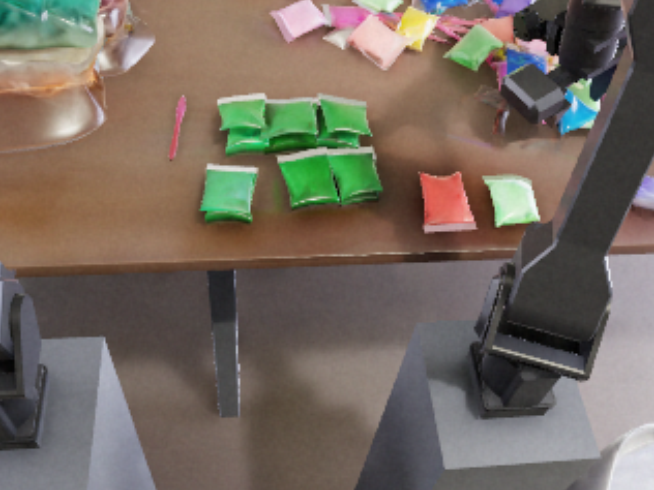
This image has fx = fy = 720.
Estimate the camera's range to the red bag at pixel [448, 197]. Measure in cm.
75.7

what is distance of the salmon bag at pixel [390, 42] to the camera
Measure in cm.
90.0

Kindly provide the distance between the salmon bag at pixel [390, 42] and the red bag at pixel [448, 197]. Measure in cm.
25.7

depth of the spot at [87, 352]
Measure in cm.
64.3

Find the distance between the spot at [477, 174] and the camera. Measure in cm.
80.3

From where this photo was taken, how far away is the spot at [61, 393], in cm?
62.0

